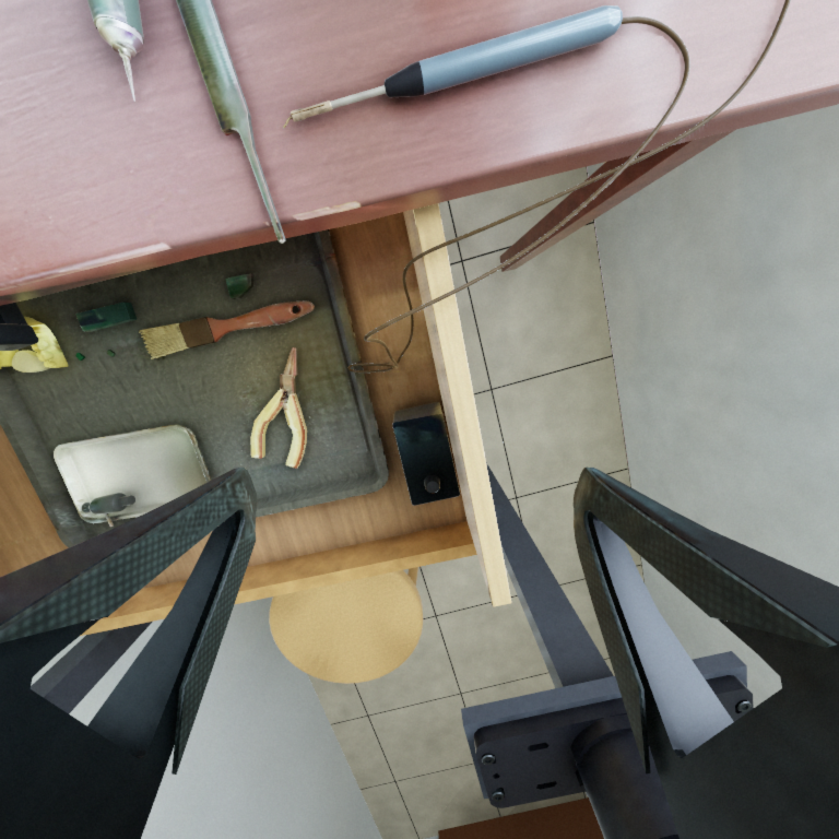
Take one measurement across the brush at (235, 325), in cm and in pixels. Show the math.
Physical size ≈ 17.1 cm
Endpoints: (147, 344), (313, 309)
Apparent size = √((313 - 147)² + (344 - 309)²) = 170 px
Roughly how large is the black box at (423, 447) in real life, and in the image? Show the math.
Physical size ≈ 9.9 cm
Endpoints: (414, 406), (435, 501)
Apparent size = √((435 - 414)² + (501 - 406)²) = 97 px
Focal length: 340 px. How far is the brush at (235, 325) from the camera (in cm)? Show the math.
Depth = focal length × physical size / apparent size = 340 × 17.1 / 170 = 34.2 cm
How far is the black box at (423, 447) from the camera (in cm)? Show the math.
Depth = focal length × physical size / apparent size = 340 × 9.9 / 97 = 34.7 cm
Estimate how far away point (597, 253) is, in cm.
102.6
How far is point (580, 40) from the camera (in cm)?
15.8
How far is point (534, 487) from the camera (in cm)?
120.3
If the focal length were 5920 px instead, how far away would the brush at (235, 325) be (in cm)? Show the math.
Depth = focal length × physical size / apparent size = 5920 × 17.1 / 170 = 595.5 cm
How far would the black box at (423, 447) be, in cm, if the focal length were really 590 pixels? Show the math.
Depth = focal length × physical size / apparent size = 590 × 9.9 / 97 = 60.2 cm
